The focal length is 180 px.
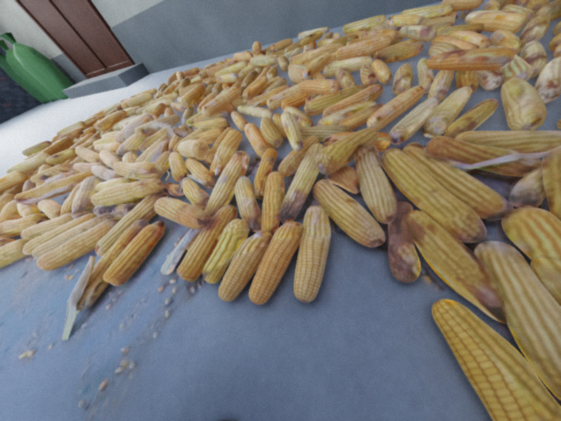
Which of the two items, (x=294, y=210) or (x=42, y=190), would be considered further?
(x=42, y=190)

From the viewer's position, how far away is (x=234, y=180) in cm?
44.7

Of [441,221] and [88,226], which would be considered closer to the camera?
[441,221]

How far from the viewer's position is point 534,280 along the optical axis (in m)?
0.20

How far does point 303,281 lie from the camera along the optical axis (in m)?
0.25

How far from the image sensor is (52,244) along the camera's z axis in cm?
45.4

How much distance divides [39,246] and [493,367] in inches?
34.64

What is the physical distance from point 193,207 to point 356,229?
1.058 feet

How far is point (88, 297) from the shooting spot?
1.137 feet

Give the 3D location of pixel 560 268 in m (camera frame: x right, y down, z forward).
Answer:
(0.315, 0.065, 0.197)

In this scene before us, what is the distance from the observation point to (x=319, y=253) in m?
0.27

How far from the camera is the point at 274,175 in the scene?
41.0cm

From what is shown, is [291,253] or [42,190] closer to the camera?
[291,253]

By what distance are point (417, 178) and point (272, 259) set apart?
0.29 meters

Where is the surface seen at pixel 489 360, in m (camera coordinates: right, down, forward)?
(0.200, 0.144, 0.168)

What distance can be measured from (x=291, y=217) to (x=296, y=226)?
42 millimetres

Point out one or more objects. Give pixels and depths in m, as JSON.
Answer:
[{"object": "long ear", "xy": [434, 194], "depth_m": 0.283}]

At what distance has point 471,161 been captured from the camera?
1.003ft
